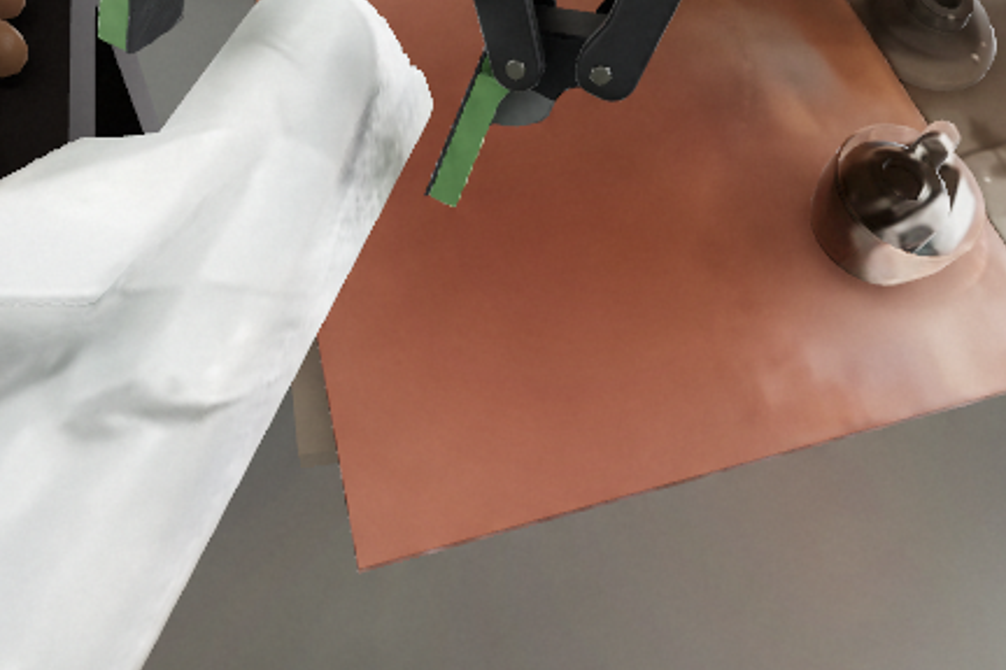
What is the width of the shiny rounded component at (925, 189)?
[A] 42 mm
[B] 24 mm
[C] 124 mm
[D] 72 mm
C
